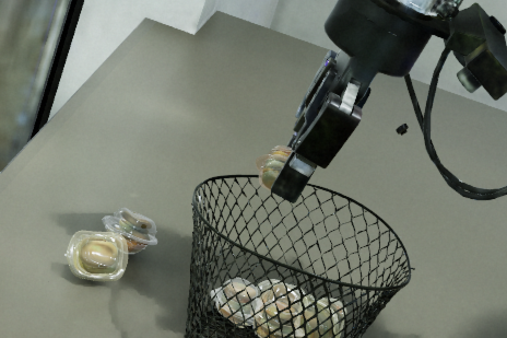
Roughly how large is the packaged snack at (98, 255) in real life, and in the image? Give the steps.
True span ≈ 5.1 cm
Edges: (64, 255), (127, 255)
Span in the image = 127 − 64 = 63 px
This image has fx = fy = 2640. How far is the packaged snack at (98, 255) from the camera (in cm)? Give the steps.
Distance = focal length × true span ÷ span in the image = 2640 × 5.1 ÷ 63 = 213.7 cm
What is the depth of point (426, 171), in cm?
259.0
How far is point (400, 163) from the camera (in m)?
2.586
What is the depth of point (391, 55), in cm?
196.2
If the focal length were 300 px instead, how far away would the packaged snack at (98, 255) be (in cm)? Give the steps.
Distance = focal length × true span ÷ span in the image = 300 × 5.1 ÷ 63 = 24.3 cm
